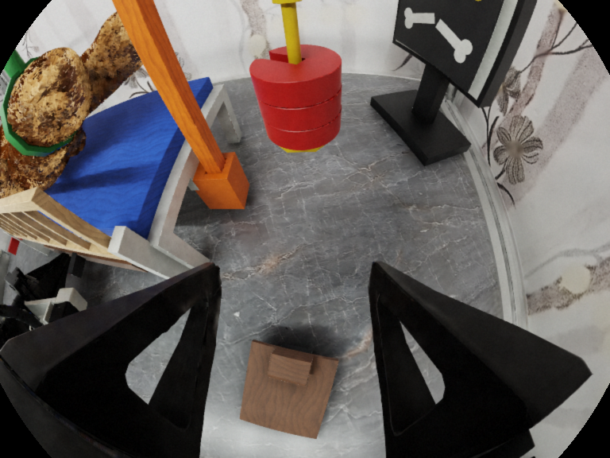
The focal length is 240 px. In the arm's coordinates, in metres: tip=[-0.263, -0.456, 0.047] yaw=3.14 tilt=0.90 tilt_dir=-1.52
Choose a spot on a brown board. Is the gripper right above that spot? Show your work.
Brown board: pixel (287, 390)
Going straight down, the gripper lands at: (308, 307)
Offset right in the image ~ -0.016 m
Offset up in the image ~ -0.072 m
Image right, in the arm's axes = (cos(yaw), sin(yaw)) = (cos(3.14), sin(3.14)) = (-1.000, 0.002)
Image up, in the arm's axes = (-sin(yaw), cos(yaw)) = (-0.002, -1.000)
Move = offset right * image right + offset up * image up = -0.016 * (-1.000, 0.002) + (-0.072) * (-0.002, -1.000) = (0.016, 0.072) m
New position = tip + move = (-0.263, -0.456) + (0.016, 0.072) = (-0.247, -0.384) m
Distance to move = sqrt(0.016**2 + 0.072**2) = 0.074 m
Lined up (within 0.02 m)? 0.074 >= 0.02, so no
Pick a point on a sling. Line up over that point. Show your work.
Sling: pixel (52, 148)
Going straight down, the gripper lands at: (308, 307)
Offset right in the image ~ -0.173 m
Offset up in the image ~ 0.072 m
Image right, in the arm's axes = (cos(yaw), sin(yaw)) = (cos(3.14), sin(3.14)) = (-1.000, 0.002)
Image up, in the arm's axes = (-sin(yaw), cos(yaw)) = (-0.002, -1.000)
Move = offset right * image right + offset up * image up = -0.173 * (-1.000, 0.002) + 0.072 * (-0.002, -1.000) = (0.173, -0.072) m
New position = tip + move = (-0.263, -0.456) + (0.173, -0.072) = (-0.090, -0.528) m
Distance to move = sqrt(0.173**2 + (-0.072)**2) = 0.187 m
Lined up already (within 0.02 m)? 0.187 >= 0.02, so no
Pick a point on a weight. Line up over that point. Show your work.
Weight: pixel (291, 92)
Going straight down, the gripper lands at: (308, 307)
Offset right in the image ~ 0.002 m
Offset up in the image ~ 0.069 m
Image right, in the arm's axes = (cos(yaw), sin(yaw)) = (cos(3.14), sin(3.14)) = (-1.000, 0.002)
Image up, in the arm's axes = (-sin(yaw), cos(yaw)) = (-0.002, -1.000)
Move = offset right * image right + offset up * image up = 0.002 * (-1.000, 0.002) + 0.069 * (-0.002, -1.000) = (-0.002, -0.069) m
New position = tip + move = (-0.263, -0.456) + (-0.002, -0.069) = (-0.265, -0.525) m
Distance to move = sqrt((-0.002)**2 + (-0.069)**2) = 0.069 m
Lined up already (within 0.02 m)? 0.069 >= 0.02, so no
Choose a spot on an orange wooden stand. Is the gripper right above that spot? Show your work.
Orange wooden stand: pixel (155, 48)
Going straight down, the gripper lands at: (308, 307)
Offset right in the image ~ -0.069 m
Offset up in the image ~ 0.100 m
Image right, in the arm's axes = (cos(yaw), sin(yaw)) = (cos(3.14), sin(3.14)) = (-1.000, 0.002)
Image up, in the arm's axes = (-sin(yaw), cos(yaw)) = (-0.002, -1.000)
Move = offset right * image right + offset up * image up = -0.069 * (-1.000, 0.002) + 0.100 * (-0.002, -1.000) = (0.069, -0.100) m
New position = tip + move = (-0.263, -0.456) + (0.069, -0.100) = (-0.194, -0.556) m
Distance to move = sqrt(0.069**2 + (-0.100)**2) = 0.121 m
Lined up (within 0.02 m)? 0.121 >= 0.02, so no
